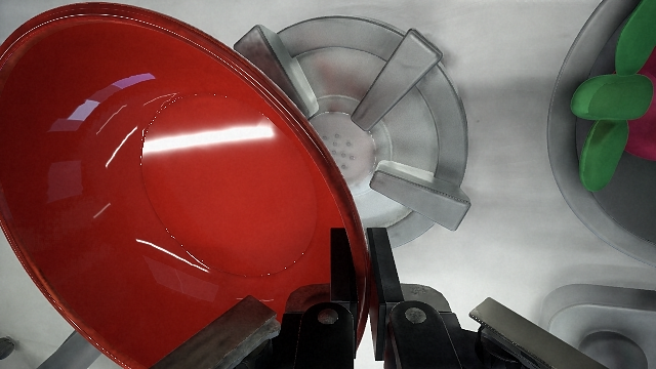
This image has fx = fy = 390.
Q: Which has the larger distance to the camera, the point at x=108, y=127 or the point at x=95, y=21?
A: point at x=108, y=127
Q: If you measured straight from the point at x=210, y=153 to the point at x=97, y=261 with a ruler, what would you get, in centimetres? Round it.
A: 8
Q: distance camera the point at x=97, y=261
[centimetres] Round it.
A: 19
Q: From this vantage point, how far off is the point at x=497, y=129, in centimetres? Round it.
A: 19
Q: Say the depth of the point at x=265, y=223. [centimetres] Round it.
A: 18
